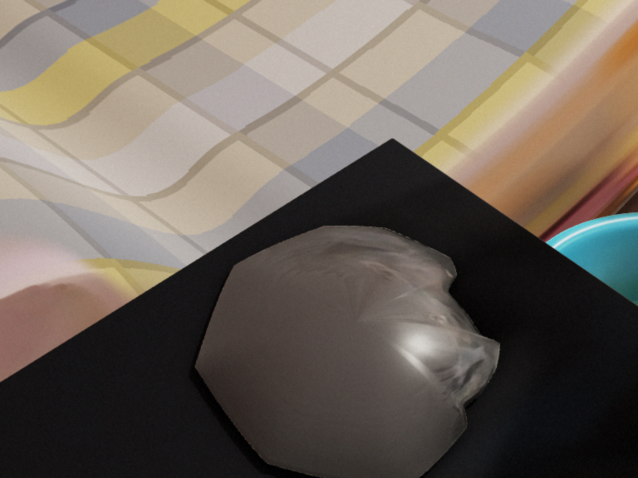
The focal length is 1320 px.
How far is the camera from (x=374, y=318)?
0.777 metres

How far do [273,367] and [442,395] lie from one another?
0.325 ft

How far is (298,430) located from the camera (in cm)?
74.0

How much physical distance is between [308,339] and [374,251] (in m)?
0.102

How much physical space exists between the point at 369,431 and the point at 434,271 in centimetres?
14.0

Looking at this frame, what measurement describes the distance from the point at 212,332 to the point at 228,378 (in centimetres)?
4.0

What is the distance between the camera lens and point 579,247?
1381 millimetres

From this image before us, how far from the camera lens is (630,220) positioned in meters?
1.399

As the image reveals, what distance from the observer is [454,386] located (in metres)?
0.771

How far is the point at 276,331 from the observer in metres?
0.775

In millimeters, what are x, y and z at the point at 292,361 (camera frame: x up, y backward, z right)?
(-71, -759, -16)

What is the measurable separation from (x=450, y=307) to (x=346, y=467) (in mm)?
138

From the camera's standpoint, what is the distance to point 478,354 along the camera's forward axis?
31.21 inches

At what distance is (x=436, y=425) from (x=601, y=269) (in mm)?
702

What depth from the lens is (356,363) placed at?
0.755 m

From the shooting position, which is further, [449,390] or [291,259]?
[291,259]

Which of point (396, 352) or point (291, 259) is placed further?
point (291, 259)

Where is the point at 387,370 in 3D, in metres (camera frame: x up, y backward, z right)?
(-0.076, -0.755, 0.039)

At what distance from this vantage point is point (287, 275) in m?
0.816

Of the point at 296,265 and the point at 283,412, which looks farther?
the point at 296,265

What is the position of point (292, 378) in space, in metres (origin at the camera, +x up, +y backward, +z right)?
(-0.080, -0.753, -0.015)
